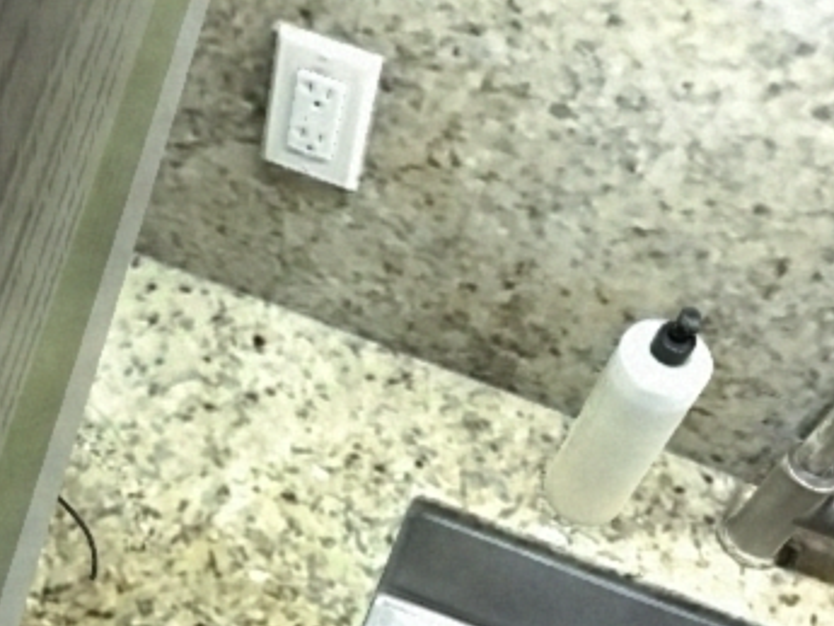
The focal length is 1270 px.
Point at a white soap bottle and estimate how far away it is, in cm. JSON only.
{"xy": [656, 404], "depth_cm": 81.4}
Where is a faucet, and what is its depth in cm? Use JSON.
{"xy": [779, 506], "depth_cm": 89.3}
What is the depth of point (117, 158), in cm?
22.3
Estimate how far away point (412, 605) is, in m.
1.07
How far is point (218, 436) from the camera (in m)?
0.95
